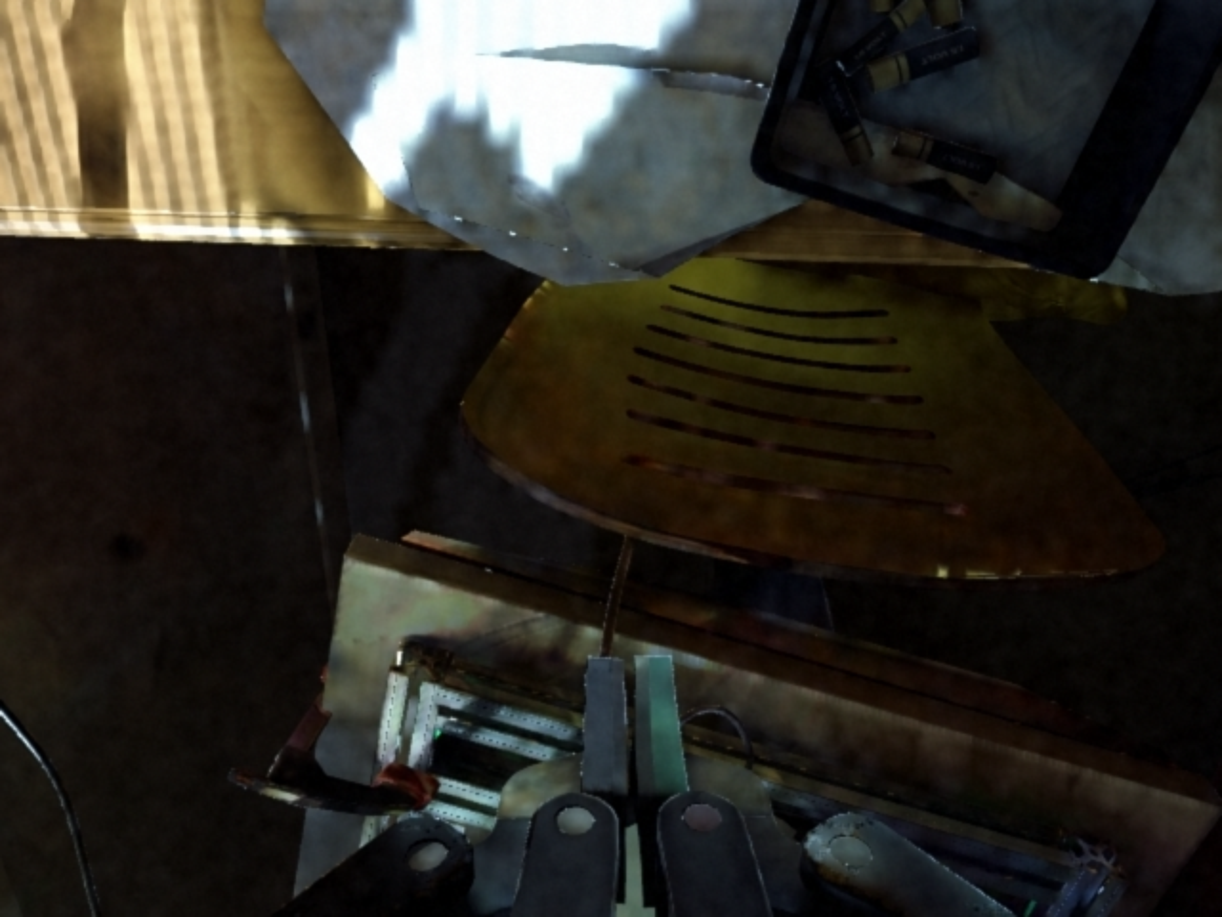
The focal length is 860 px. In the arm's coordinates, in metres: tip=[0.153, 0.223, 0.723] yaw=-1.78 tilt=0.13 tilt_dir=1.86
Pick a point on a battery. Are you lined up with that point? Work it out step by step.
Battery: pixel (869, 46)
Where the gripper would land: (700, 214)
Error right in the picture ≈ 0.080 m
Error up in the picture ≈ 0.120 m
Picture right, in the arm's axes = (cos(yaw), sin(yaw)) = (cos(-1.78), sin(-1.78)) = (-0.208, -0.978)
Picture up, in the arm's axes = (-sin(yaw), cos(yaw)) = (0.978, -0.208)
Move = error right · picture right + error up · picture up = 0.080 · (-0.208, -0.978) + 0.120 · (0.978, -0.208) = (0.101, -0.103) m
Goal = tip + move = (0.153, 0.223) + (0.101, -0.103) = (0.254, 0.120) m
Distance to move = √(0.101² + (-0.103)²) = 0.144 m
Lined up (within 0.02 m)? 0.144 ≥ 0.02, so no
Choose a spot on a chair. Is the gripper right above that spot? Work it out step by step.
Chair: pixel (883, 447)
Where the gripper would land: (700, 214)
Error right in the picture ≈ 0.128 m
Error up in the picture ≈ -0.115 m
Picture right, in the arm's axes = (cos(yaw), sin(yaw)) = (cos(-1.78), sin(-1.78)) = (-0.208, -0.978)
Picture up, in the arm's axes = (-sin(yaw), cos(yaw)) = (0.978, -0.208)
Move = error right · picture right + error up · picture up = 0.128 · (-0.208, -0.978) + (-0.115) · (0.978, -0.208) = (-0.139, -0.101) m
Goal = tip + move = (0.153, 0.223) + (-0.139, -0.101) = (0.014, 0.122) m
Distance to move = √((-0.139)² + (-0.101)²) = 0.172 m
Lined up (within 0.02 m)? 0.172 ≥ 0.02, so no
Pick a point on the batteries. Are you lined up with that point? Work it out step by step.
Batteries: pixel (875, 75)
Where the gripper would land: (700, 214)
Error right in the picture ≈ 0.083 m
Error up in the picture ≈ 0.108 m
Picture right, in the arm's axes = (cos(yaw), sin(yaw)) = (cos(-1.78), sin(-1.78)) = (-0.208, -0.978)
Picture up, in the arm's axes = (-sin(yaw), cos(yaw)) = (0.978, -0.208)
Move = error right · picture right + error up · picture up = 0.083 · (-0.208, -0.978) + 0.108 · (0.978, -0.208) = (0.088, -0.104) m
Goal = tip + move = (0.153, 0.223) + (0.088, -0.104) = (0.241, 0.119) m
Distance to move = √(0.088² + (-0.104)²) = 0.136 m
Lined up (within 0.02 m)? 0.136 ≥ 0.02, so no
